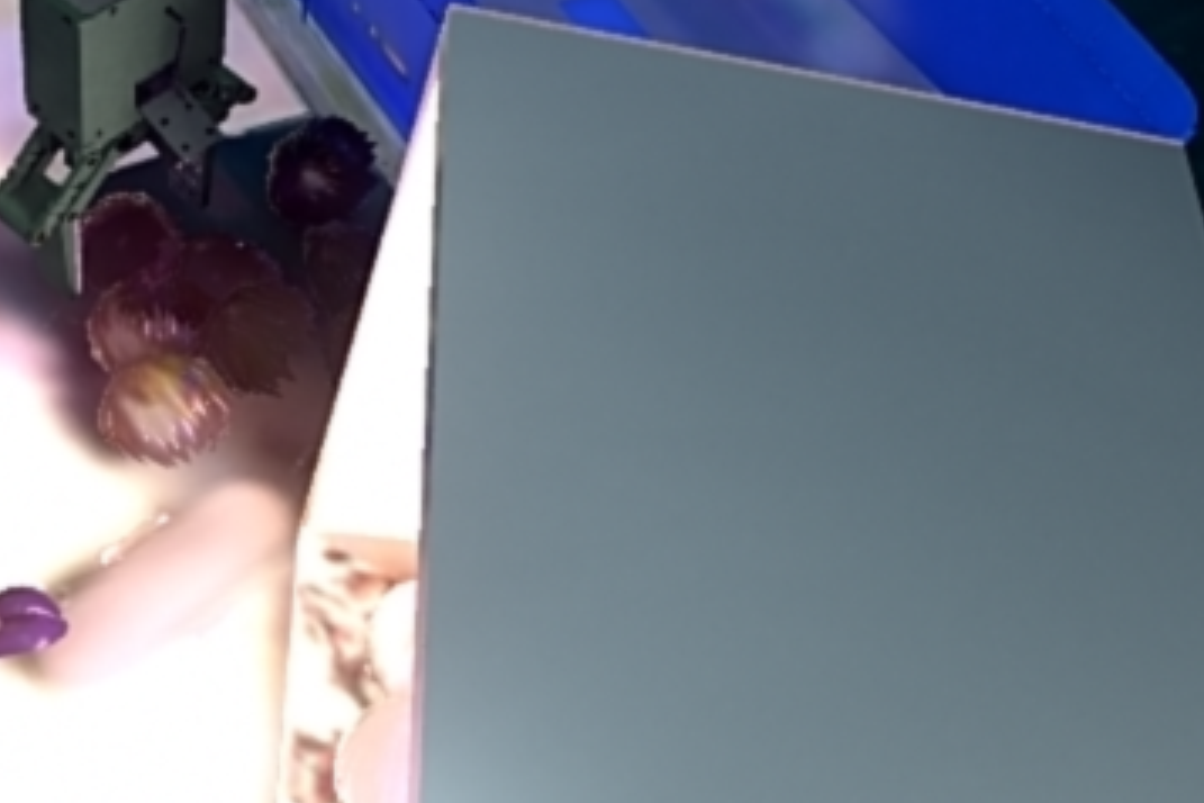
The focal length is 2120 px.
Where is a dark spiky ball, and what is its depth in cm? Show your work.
Pixel: (308, 190)
Opposite edges: (270, 170), (366, 170)
Apparent span = 366 - 270 = 96 px
True span ~ 5.4 cm
Distance = focal length * true span / apparent span = 2120 * 5.4 / 96 = 119.2 cm
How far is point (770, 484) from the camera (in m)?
0.745
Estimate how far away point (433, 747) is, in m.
0.636
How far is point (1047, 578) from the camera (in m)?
0.762
